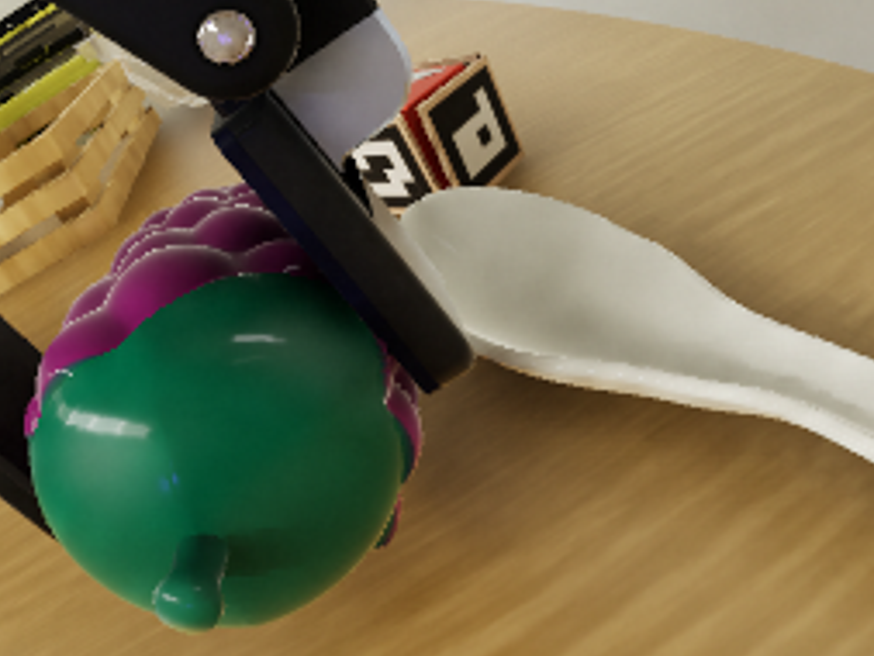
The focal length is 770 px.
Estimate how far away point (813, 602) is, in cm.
7.9
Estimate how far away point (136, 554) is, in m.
0.071
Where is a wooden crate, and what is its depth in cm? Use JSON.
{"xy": [74, 201], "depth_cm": 29.2}
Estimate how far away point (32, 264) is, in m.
0.306
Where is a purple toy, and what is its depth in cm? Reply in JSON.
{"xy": [202, 405], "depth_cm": 6.6}
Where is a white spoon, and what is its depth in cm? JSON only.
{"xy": [582, 329], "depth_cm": 12.7}
